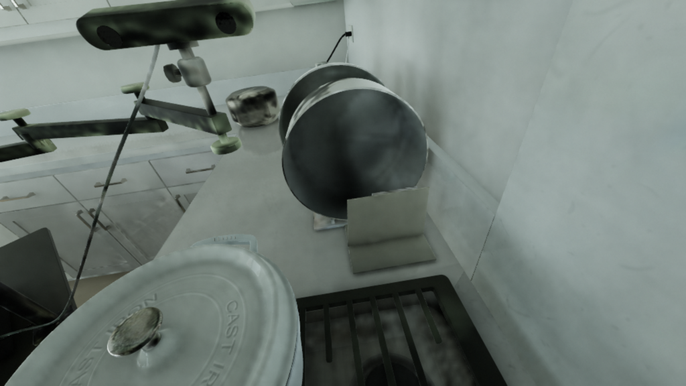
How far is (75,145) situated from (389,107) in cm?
172.4

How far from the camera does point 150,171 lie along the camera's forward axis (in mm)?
1225

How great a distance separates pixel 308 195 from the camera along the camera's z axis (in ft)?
1.777

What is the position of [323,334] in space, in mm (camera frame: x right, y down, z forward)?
(-31, 219, 365)

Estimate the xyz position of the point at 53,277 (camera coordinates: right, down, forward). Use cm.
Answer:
(-96.4, 28.3, 78.3)

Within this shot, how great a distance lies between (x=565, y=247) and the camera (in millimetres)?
221

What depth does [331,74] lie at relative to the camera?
570mm

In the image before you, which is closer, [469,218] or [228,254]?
[228,254]

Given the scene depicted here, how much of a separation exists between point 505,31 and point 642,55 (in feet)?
0.542

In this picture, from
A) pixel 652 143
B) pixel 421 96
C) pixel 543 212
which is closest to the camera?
pixel 652 143

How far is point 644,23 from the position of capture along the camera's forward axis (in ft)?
0.477

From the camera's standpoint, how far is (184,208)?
137.7 centimetres

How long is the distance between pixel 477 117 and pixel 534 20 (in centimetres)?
12.9

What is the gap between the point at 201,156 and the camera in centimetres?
120.8

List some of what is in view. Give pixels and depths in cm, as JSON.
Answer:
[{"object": "hob grate", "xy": [488, 371], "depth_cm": 26.6}, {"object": "pot lids", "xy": [362, 152], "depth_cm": 57.7}, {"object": "light blue dutch oven", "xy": [293, 374], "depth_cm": 20.2}, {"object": "stand", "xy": [374, 232], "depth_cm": 47.2}, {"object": "shiny metallic container", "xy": [260, 110], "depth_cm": 112.2}]

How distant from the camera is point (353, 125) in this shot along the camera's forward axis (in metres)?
0.535

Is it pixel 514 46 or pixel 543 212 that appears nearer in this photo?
pixel 543 212

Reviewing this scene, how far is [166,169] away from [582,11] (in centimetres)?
152.2
